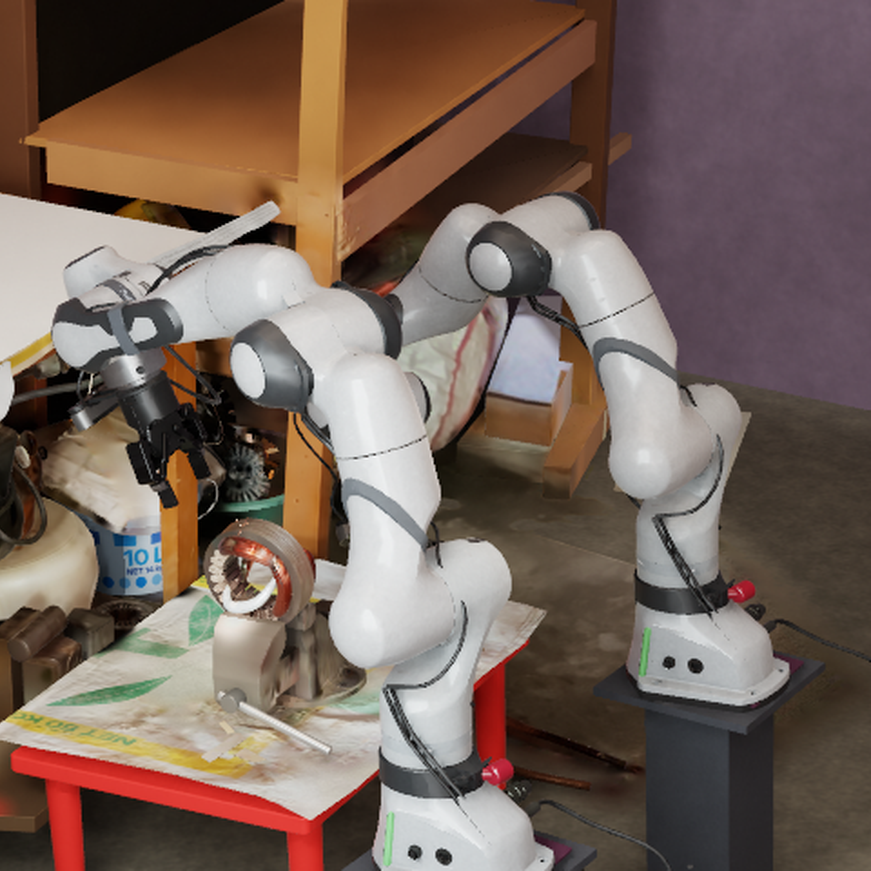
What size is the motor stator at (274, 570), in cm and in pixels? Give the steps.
Actual size: about 15.4 cm
Edge pixels: (205, 557), (315, 579)
Size in pixels = sqrt((315 - 205)^2 + (579 - 557)^2) = 112 px
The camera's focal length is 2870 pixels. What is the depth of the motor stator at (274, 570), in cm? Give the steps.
Depth = focal length * actual size / size in pixels = 2870 * 15.4 / 112 = 394.6 cm
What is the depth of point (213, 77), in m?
4.94
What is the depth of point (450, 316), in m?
3.97
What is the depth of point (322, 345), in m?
3.36
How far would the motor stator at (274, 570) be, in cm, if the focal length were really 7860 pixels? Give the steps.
Depth = focal length * actual size / size in pixels = 7860 * 15.4 / 112 = 1080.8 cm
